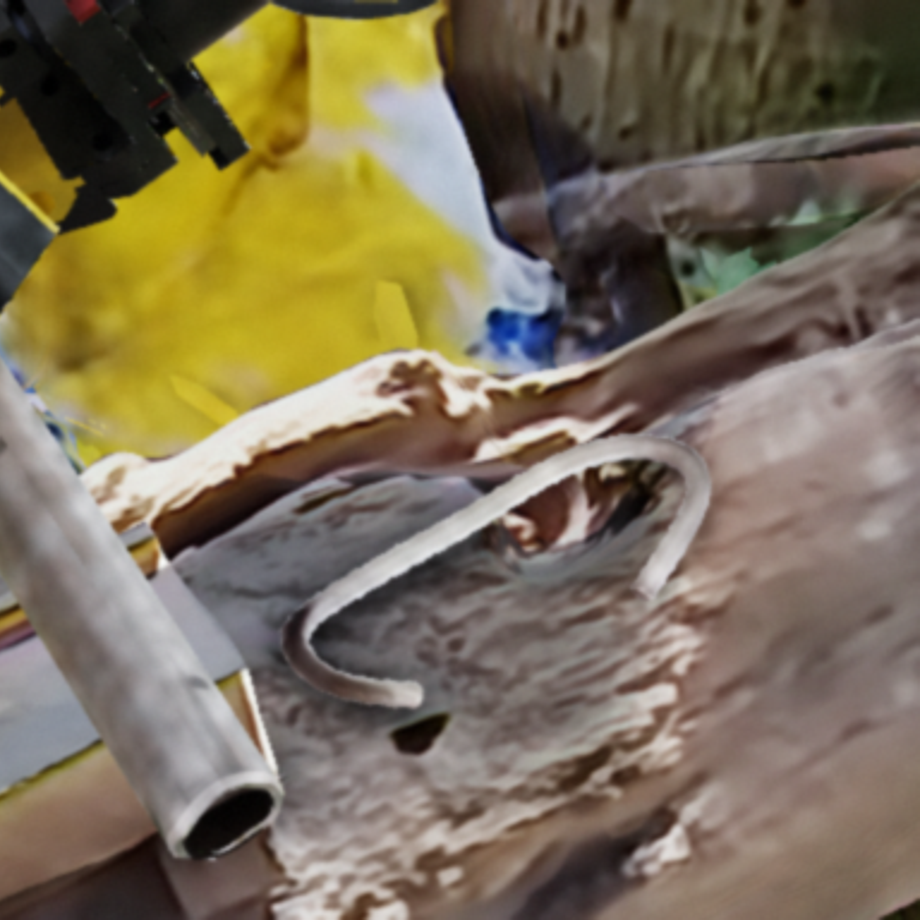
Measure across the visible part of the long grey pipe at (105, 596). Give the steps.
Real size: about 2.7 cm
Edges: (40, 639), (142, 572)
Apparent size = sqrt((142 - 40)^2 + (639 - 572)^2) = 122 px
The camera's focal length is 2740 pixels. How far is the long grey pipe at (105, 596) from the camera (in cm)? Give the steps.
Depth = focal length * real size / apparent size = 2740 * 2.7 / 122 = 60.6 cm
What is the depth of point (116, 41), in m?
0.663
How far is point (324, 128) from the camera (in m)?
1.349
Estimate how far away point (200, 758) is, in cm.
57.5
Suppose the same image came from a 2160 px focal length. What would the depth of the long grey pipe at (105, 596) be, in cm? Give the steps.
Depth = focal length * real size / apparent size = 2160 * 2.7 / 122 = 47.8 cm
